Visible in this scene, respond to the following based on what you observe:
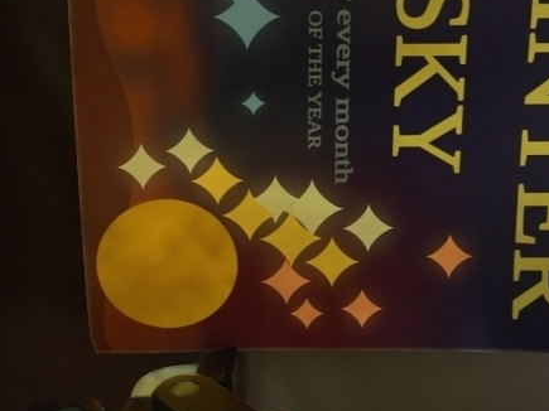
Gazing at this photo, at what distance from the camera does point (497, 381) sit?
167 mm

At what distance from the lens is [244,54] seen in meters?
0.118

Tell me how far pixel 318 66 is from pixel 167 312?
57 mm

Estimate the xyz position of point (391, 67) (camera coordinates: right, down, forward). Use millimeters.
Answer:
(22, -26, 118)

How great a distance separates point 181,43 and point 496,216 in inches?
2.68

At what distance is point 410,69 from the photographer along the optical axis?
0.117m

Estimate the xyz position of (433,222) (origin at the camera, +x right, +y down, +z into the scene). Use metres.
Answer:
(0.031, 0.003, 0.123)

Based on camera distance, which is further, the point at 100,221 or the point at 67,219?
the point at 67,219

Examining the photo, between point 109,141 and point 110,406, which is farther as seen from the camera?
point 110,406

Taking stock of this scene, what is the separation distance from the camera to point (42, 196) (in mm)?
160

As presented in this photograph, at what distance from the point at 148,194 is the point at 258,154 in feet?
0.073

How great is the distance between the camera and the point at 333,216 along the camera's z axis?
12.4 cm

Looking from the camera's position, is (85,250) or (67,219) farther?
(67,219)

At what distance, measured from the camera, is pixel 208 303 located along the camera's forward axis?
12.9 centimetres

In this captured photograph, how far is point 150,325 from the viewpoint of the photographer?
0.426 ft

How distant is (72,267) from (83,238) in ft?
0.137

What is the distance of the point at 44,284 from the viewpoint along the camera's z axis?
0.166m

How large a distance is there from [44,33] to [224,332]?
80 mm

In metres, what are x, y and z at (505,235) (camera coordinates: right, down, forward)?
(0.045, 0.006, 0.123)

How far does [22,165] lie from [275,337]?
0.250ft

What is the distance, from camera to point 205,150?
12.2cm
